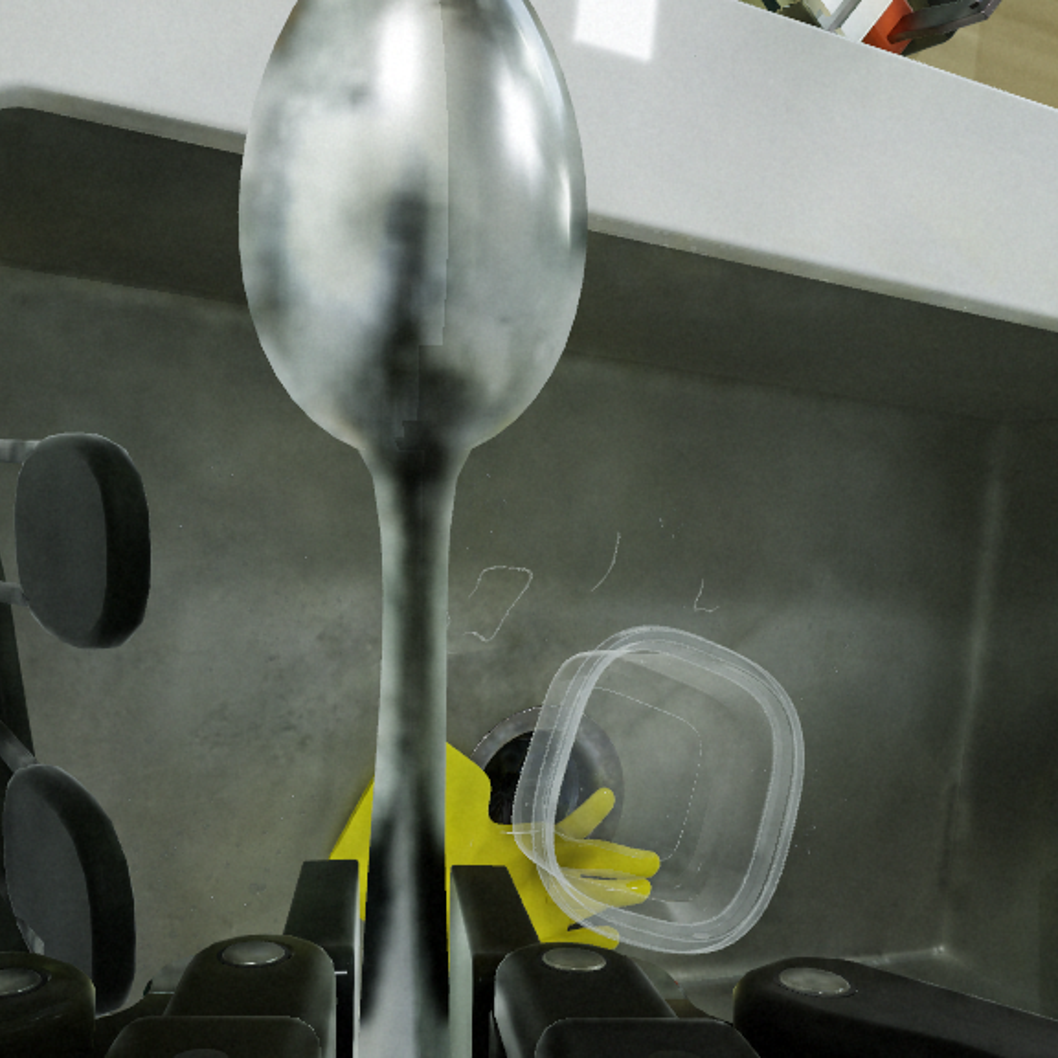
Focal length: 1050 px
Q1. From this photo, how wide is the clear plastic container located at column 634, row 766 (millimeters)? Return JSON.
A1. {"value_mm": 166}

